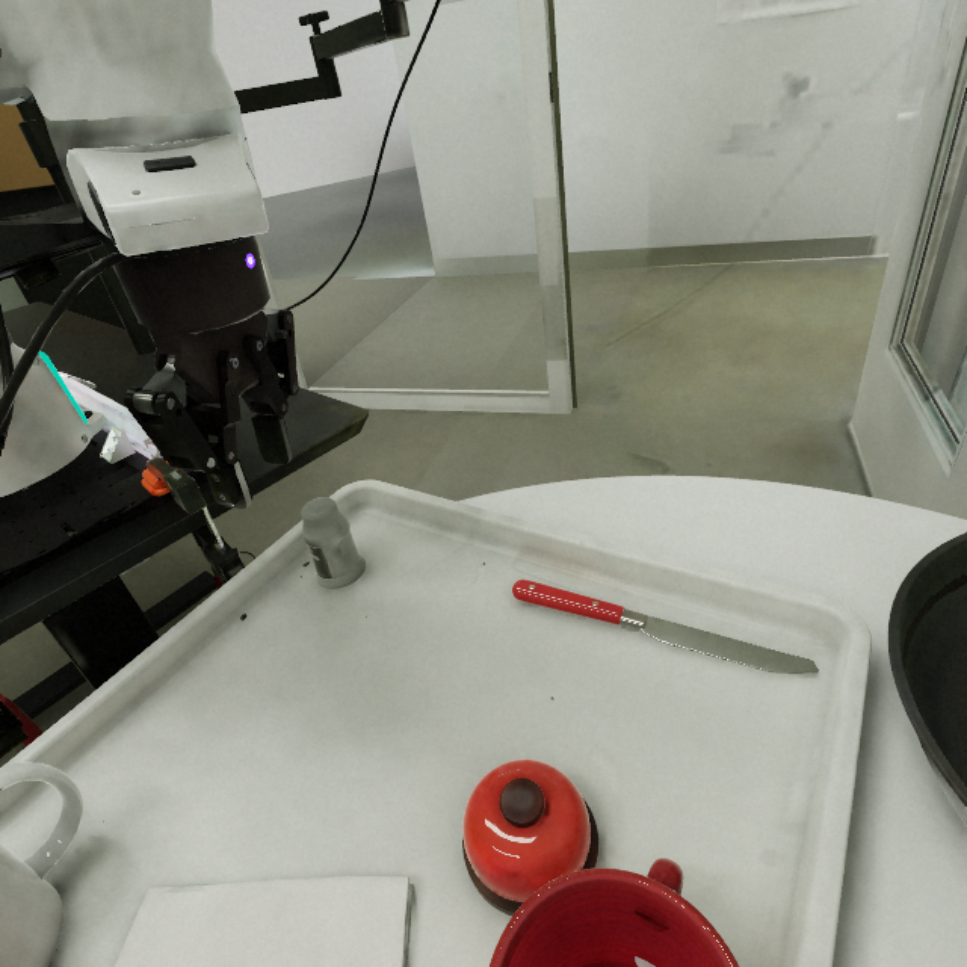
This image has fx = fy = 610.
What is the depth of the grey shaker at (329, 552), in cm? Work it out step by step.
True span ~ 3.5 cm
Endpoints: (312, 558), (354, 544)
Span in the image = sqrt((354 - 312)**2 + (558 - 544)**2) = 44 px
Distance from the camera = focal length * true span / span in the image = 610 * 3.5 / 44 = 48.5 cm
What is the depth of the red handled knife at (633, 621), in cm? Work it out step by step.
True span ~ 20.8 cm
Endpoints: (512, 587), (816, 673)
Span in the image = sqrt((816 - 512)**2 + (673 - 587)**2) = 316 px
Distance from the camera = focal length * true span / span in the image = 610 * 20.8 / 316 = 40.2 cm
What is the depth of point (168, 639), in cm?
45.7
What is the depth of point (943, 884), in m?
0.293
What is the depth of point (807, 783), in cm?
33.1
